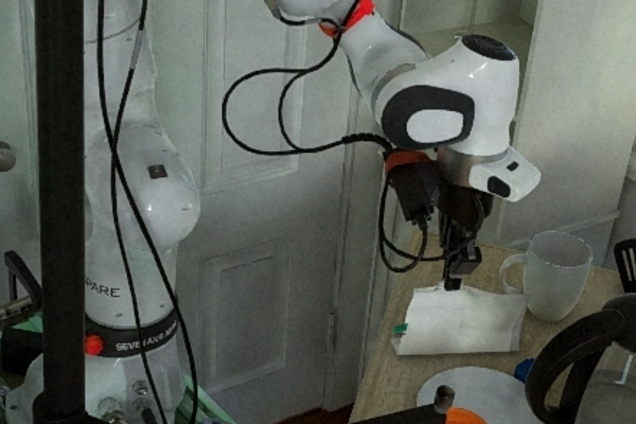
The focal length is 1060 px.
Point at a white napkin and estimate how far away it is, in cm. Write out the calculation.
Position in the image: (460, 329)
Endpoints: (406, 316), (523, 316)
Size in the image = 523 - 406 = 117 px
Physical size ≈ 16.8 cm
Distance = focal length · physical size / size in the image = 1060 · 16.8 / 117 = 152.2 cm
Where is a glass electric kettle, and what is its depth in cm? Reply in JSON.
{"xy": [612, 365], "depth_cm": 127.5}
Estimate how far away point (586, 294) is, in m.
1.65
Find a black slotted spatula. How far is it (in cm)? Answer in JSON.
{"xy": [628, 284], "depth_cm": 165.7}
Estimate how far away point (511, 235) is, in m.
1.87
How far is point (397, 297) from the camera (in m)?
1.58
